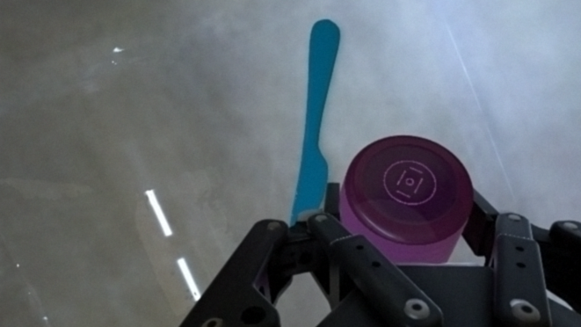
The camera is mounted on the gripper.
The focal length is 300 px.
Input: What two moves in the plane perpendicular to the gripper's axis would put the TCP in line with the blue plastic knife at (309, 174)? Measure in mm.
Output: The gripper should go 53 millimetres to the left and 15 millimetres down.
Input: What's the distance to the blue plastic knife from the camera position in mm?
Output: About 239 millimetres.
